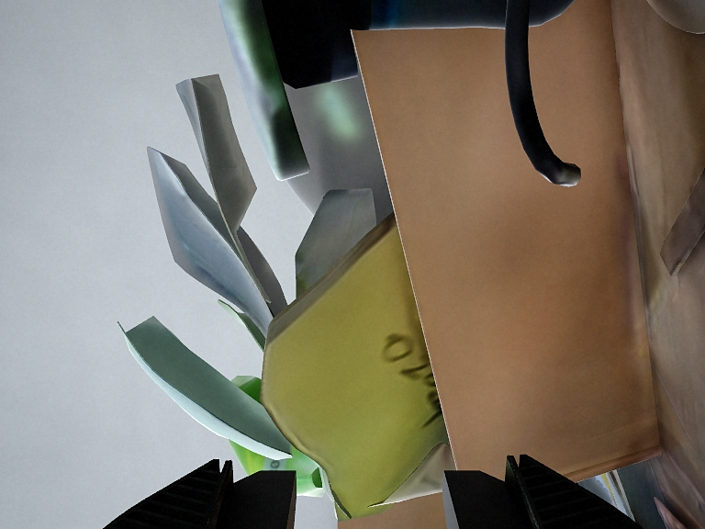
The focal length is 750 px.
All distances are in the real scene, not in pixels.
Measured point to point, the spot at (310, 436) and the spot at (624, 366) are 16.7 cm apart.
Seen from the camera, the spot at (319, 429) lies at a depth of 38.2 cm.
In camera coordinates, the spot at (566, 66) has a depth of 32.0 cm.
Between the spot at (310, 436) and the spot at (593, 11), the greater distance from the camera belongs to the spot at (310, 436).
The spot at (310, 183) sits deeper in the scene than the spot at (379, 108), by 14.7 cm.
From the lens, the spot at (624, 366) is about 39.1 cm away.
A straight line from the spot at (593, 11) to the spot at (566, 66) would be 2.4 cm long.
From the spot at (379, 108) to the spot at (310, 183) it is 15.3 cm.
